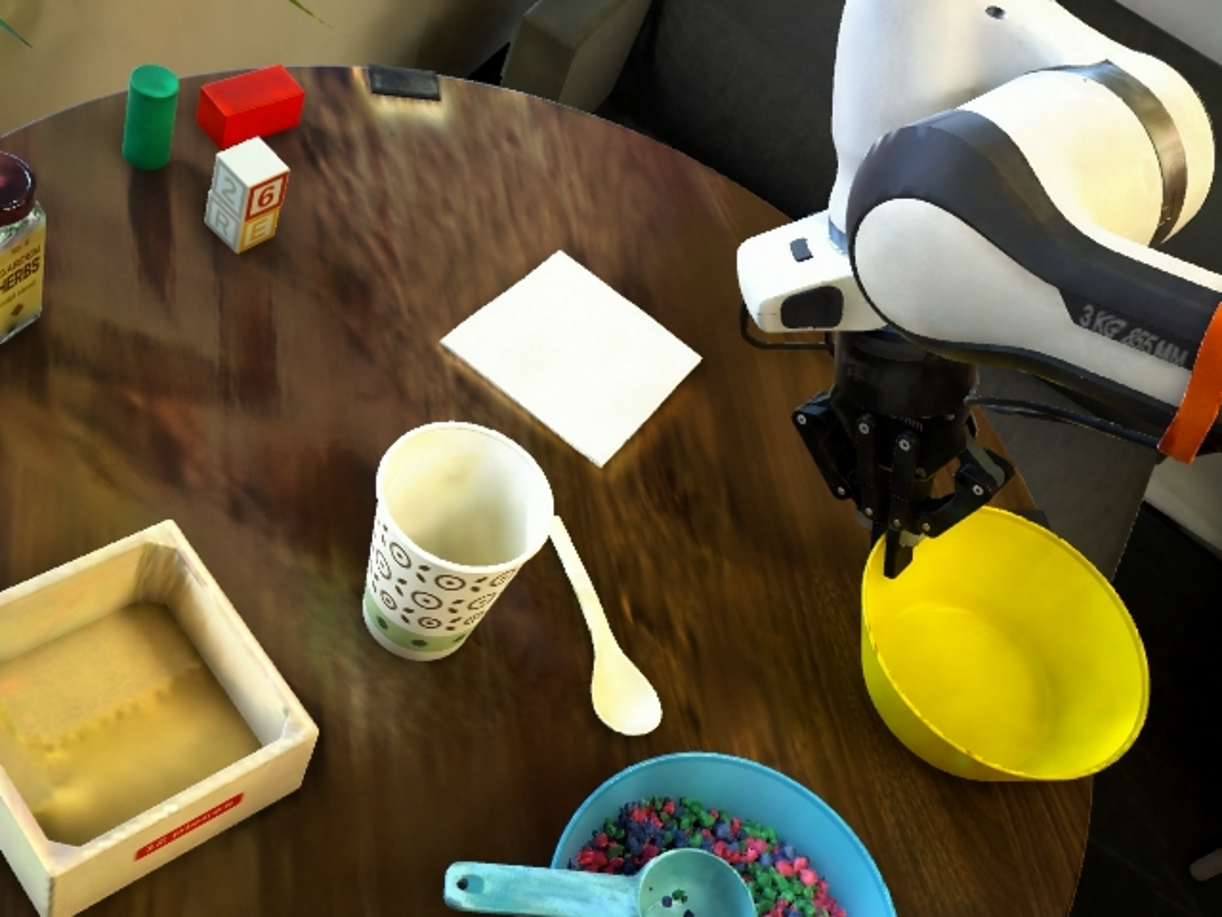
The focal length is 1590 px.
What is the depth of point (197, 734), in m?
0.77
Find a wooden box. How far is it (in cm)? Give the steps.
Pixel: (132, 627)
Edge pixels: (38, 575), (192, 848)
Span in pixels = √((192 - 38)² + (848 - 575)²) = 313 px
Actual span ≈ 14.3 cm
Depth = focal length · actual span / span in pixels = 1590 · 14.3 / 313 = 72.6 cm
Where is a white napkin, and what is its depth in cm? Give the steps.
Pixel: (573, 360)
Edge pixels: (500, 294), (652, 414)
Span in pixels = √((652 - 500)² + (414 - 294)²) = 194 px
Actual span ≈ 12.3 cm
Depth = focal length · actual span / span in pixels = 1590 · 12.3 / 194 = 100.8 cm
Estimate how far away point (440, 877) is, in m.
0.77
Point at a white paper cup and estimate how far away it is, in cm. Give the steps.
Pixel: (482, 522)
Edge pixels: (376, 484), (504, 589)
Span in pixels = √((504 - 376)² + (589 - 484)²) = 166 px
Actual span ≈ 8.1 cm
Depth = focal length · actual span / span in pixels = 1590 · 8.1 / 166 = 77.6 cm
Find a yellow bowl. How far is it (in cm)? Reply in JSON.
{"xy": [969, 665], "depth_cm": 94.2}
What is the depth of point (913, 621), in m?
0.95
